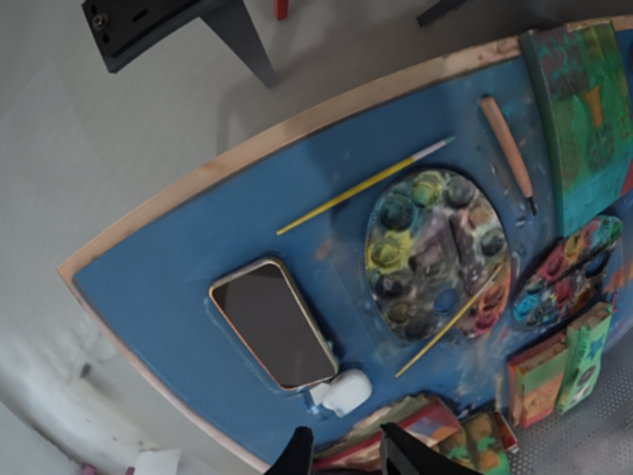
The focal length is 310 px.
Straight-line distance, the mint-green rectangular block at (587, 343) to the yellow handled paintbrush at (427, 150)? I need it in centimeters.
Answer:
about 34.2cm
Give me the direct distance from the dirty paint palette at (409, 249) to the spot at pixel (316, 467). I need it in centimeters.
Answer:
about 35.1cm
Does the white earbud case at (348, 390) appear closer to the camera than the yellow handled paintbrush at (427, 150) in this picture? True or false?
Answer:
false
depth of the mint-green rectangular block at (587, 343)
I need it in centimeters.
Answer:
about 27.8cm
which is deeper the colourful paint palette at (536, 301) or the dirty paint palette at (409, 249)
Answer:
the colourful paint palette
